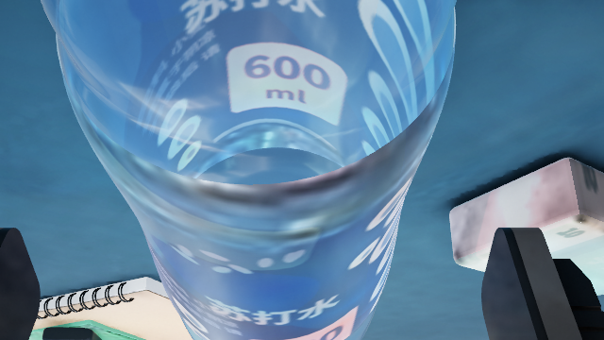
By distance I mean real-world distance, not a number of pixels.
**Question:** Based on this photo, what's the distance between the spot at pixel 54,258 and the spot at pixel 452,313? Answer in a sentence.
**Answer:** In the real scene, the spot at pixel 54,258 and the spot at pixel 452,313 are separated by 21.3 cm, point to point.

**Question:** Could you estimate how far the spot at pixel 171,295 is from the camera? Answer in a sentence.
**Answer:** The range from the camera to the spot at pixel 171,295 is 18.1 cm.

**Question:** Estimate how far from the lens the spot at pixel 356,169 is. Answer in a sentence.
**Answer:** Seen from the camera, the spot at pixel 356,169 lies at a depth of 10.3 cm.

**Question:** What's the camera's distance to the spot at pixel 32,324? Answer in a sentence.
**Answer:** The spot at pixel 32,324 appears at a camera distance of 13.1 cm.

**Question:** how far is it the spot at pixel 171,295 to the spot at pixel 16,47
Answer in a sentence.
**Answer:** The 3D distance between the spot at pixel 171,295 and the spot at pixel 16,47 comes to 7.6 cm.

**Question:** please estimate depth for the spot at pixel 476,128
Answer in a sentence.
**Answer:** Relative to the camera, the spot at pixel 476,128 sits at a depth of 21.5 cm.

